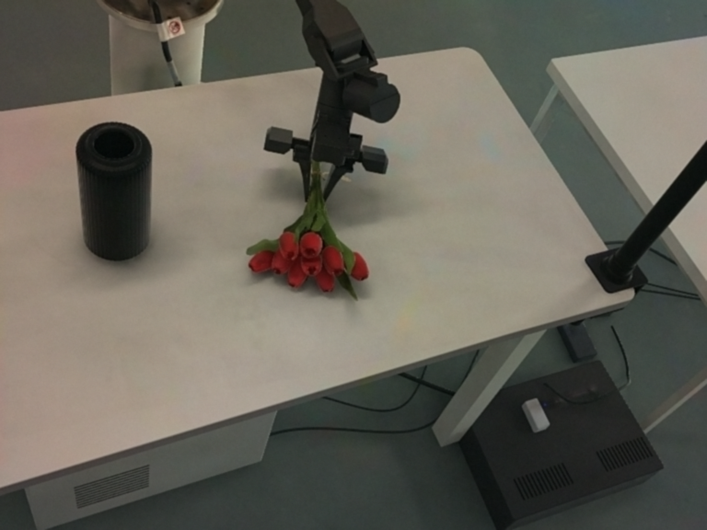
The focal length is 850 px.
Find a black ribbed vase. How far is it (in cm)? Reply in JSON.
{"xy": [119, 213], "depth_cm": 110.7}
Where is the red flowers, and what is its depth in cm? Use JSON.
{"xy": [314, 230], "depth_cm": 120.2}
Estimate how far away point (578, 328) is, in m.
2.208
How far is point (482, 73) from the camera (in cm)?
159.3
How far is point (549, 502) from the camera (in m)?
1.840
